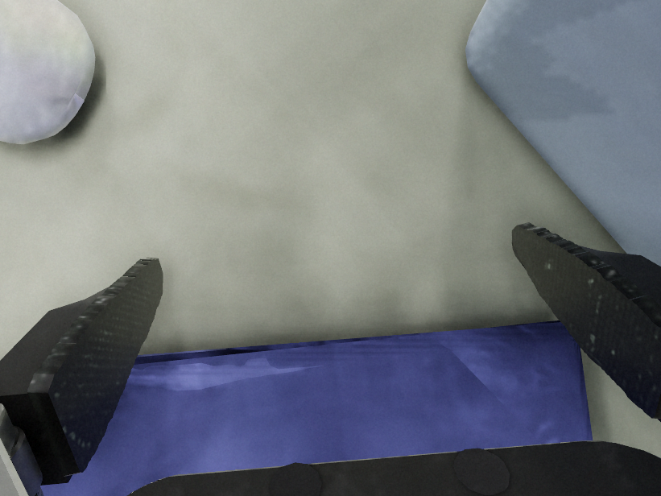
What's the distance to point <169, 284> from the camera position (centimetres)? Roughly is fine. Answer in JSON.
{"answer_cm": 14}
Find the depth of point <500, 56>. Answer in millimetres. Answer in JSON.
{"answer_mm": 127}
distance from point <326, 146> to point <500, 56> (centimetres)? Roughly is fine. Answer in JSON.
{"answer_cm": 6}
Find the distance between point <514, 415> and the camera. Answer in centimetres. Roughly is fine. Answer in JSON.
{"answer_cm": 13}
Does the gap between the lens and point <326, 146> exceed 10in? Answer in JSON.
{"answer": false}
